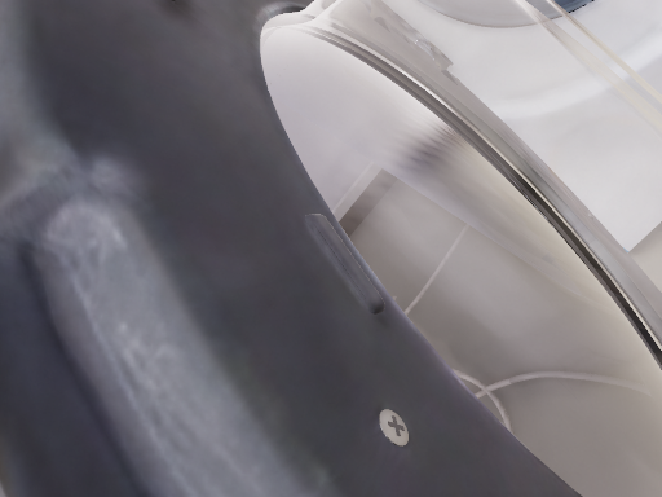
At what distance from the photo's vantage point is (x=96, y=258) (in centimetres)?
9.9

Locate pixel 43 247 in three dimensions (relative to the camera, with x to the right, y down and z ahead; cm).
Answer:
(-5.2, 0.0, 10.0)

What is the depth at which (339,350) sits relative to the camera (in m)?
0.110

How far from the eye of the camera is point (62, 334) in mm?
96

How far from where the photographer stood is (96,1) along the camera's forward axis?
13.6 centimetres

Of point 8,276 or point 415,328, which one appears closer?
point 8,276

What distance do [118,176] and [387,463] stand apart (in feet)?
0.230

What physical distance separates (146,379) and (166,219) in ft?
0.093

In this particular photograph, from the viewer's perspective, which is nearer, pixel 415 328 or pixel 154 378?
pixel 154 378

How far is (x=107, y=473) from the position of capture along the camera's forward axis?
86 mm

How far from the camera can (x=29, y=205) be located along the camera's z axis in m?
0.095

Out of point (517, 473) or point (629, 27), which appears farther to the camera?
point (629, 27)

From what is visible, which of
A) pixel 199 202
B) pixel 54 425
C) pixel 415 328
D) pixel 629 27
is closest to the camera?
pixel 54 425

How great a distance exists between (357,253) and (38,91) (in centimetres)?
7.8

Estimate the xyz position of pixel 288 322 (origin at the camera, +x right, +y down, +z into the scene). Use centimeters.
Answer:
(-0.8, 1.4, 10.4)

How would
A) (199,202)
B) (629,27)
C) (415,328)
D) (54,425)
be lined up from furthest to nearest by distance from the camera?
(629,27) → (415,328) → (199,202) → (54,425)

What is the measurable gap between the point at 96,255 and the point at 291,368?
4.0 cm

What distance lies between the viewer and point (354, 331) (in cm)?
11.7

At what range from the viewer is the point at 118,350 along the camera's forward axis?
0.309 feet

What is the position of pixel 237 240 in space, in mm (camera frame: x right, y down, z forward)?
(-19, -2, 111)

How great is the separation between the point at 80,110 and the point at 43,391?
0.052m

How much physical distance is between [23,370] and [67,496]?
2.1cm

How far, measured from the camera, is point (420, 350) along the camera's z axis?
0.131m
